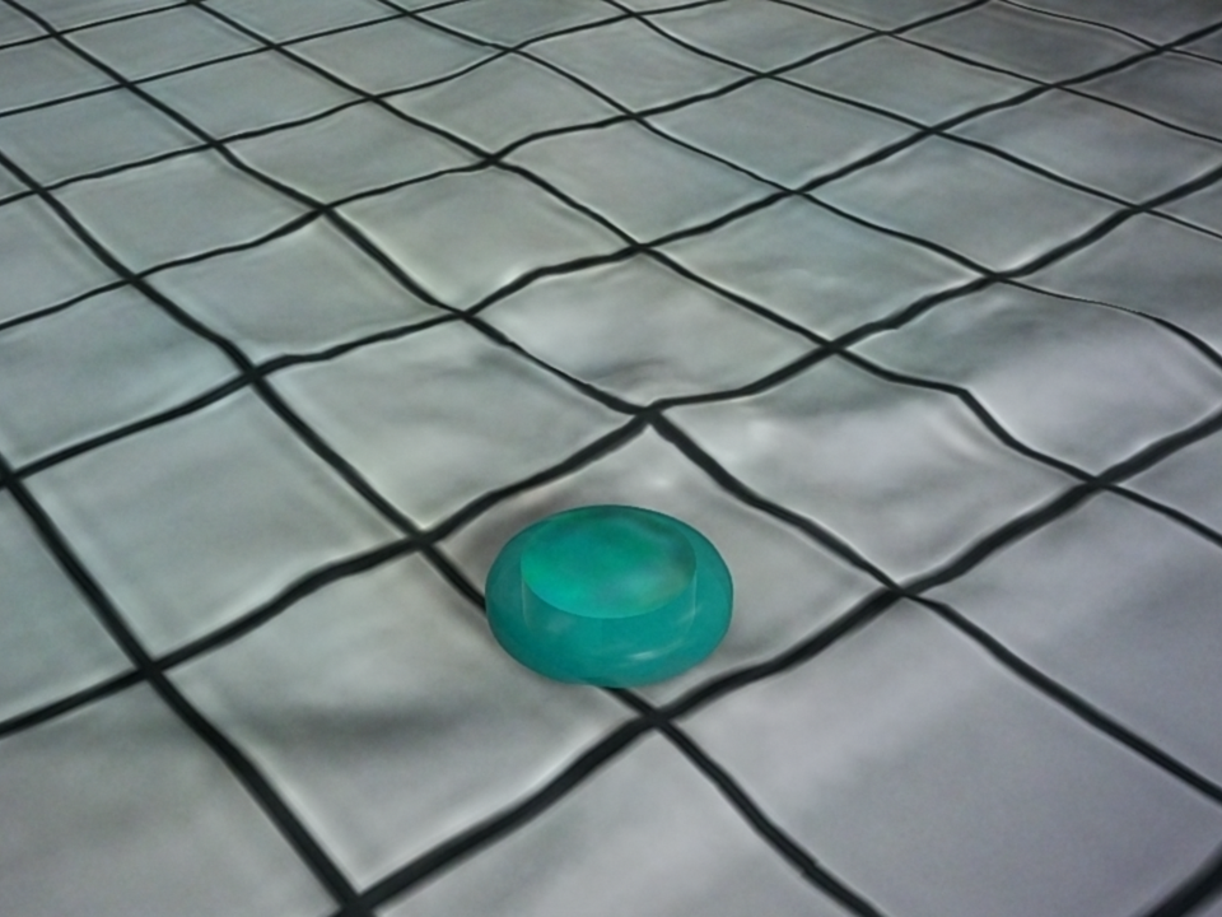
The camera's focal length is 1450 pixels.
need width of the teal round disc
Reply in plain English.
The teal round disc is roughly 0.03 m across.

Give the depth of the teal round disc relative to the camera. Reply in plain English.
The picture puts the teal round disc at a depth of 0.17 m.

